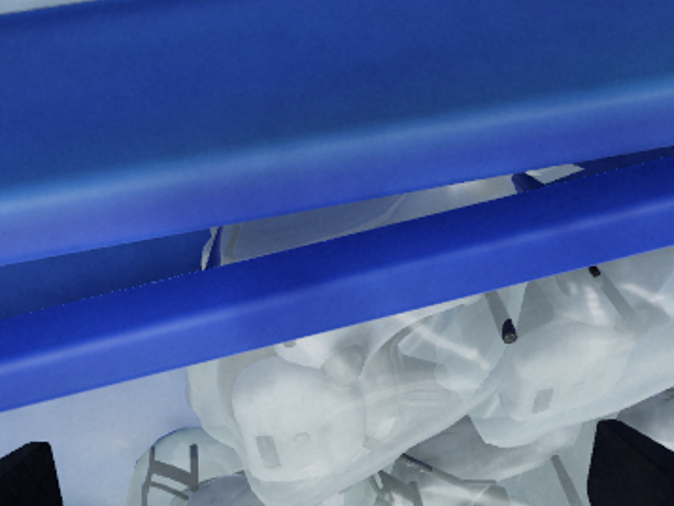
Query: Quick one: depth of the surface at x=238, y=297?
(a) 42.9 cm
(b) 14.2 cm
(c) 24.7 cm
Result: b
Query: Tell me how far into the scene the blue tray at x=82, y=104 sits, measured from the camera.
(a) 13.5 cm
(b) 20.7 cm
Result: a
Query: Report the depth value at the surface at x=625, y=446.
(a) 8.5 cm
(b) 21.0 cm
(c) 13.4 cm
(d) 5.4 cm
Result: a
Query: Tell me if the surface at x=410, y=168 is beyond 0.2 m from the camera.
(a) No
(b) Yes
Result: a
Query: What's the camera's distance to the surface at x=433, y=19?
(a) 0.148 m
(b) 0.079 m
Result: a
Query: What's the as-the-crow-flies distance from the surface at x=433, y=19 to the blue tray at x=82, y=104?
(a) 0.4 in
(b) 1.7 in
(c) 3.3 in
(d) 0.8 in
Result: c
